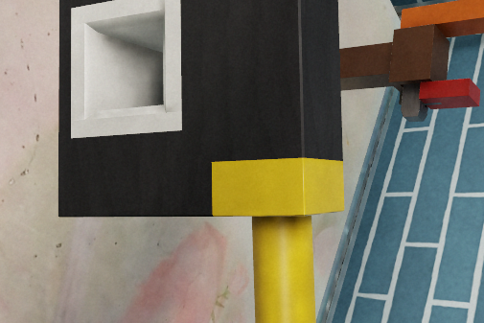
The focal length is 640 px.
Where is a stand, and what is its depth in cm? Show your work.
Location: (411, 51)
Edges: (391, 42), (398, 90)
Size in the image = √((398 − 391)² + (90 − 42)²) = 49 px
True size ≈ 3.4 cm
Depth = focal length × true size ÷ size in the image = 640 × 3.4 ÷ 49 = 44.4 cm
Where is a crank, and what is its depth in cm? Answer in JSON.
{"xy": [449, 18], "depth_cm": 43.0}
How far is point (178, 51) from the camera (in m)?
0.097
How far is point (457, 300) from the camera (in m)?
0.598
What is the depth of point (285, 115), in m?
0.089
